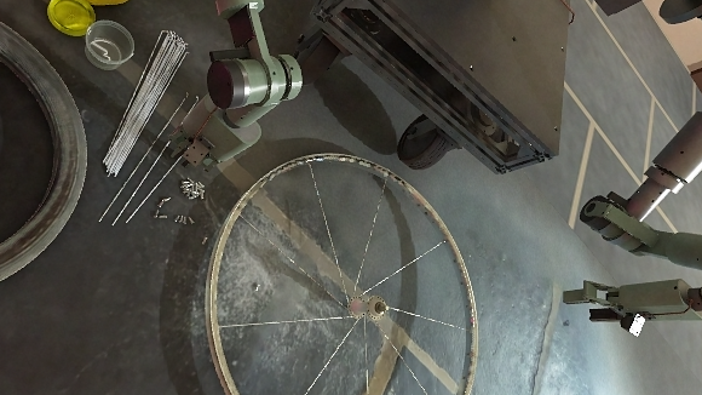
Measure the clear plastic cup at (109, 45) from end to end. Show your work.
True size ≈ 8.3 cm
Edges: (109, 20), (109, 69)
Size in the image = 69 − 20 = 49 px
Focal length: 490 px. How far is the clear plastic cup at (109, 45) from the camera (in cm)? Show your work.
Depth = focal length × true size ÷ size in the image = 490 × 8.3 ÷ 49 = 83.0 cm
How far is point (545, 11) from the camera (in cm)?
108.1
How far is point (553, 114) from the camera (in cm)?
97.9
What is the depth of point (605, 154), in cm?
193.4
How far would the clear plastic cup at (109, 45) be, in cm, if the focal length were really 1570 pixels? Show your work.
Depth = focal length × true size ÷ size in the image = 1570 × 8.3 ÷ 49 = 265.9 cm
